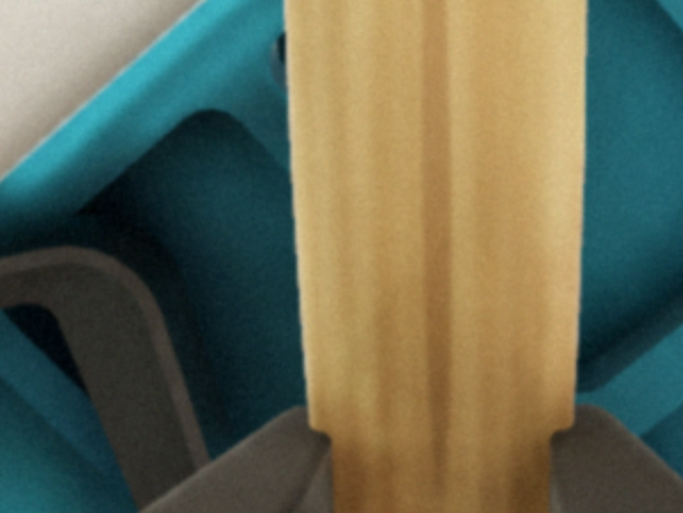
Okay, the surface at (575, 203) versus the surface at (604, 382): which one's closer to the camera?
the surface at (575, 203)

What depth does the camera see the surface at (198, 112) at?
around 134 millimetres

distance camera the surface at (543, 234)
around 73 millimetres

